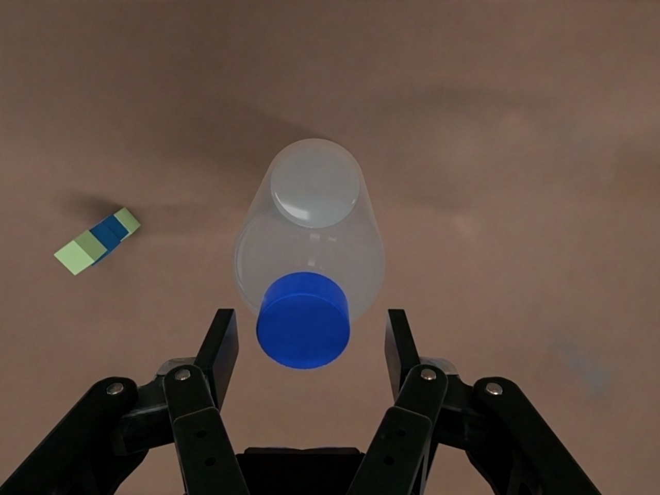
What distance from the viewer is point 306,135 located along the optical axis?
343 mm

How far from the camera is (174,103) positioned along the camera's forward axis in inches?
13.09

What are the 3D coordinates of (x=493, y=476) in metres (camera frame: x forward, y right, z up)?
(0.127, 0.048, -0.067)

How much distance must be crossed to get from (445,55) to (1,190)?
0.372 metres

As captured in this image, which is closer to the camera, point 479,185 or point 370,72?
point 370,72

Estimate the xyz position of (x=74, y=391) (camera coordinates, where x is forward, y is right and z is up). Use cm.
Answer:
(45.1, -26.5, -14.9)

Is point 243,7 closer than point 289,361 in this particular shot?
No

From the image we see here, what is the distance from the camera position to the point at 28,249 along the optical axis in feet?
1.256

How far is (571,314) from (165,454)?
0.455 m

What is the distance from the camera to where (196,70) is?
0.323 meters

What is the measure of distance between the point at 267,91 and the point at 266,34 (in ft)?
0.127

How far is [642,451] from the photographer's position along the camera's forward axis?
493mm

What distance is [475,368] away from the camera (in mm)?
442

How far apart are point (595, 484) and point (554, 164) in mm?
408

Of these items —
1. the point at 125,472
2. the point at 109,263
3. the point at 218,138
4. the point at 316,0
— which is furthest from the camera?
the point at 109,263

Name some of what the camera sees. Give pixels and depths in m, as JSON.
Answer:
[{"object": "blue cube", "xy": [109, 237], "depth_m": 0.327}, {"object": "pale green toy cube", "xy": [132, 223], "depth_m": 0.365}]

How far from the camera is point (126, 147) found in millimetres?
346

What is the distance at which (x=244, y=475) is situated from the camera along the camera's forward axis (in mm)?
105
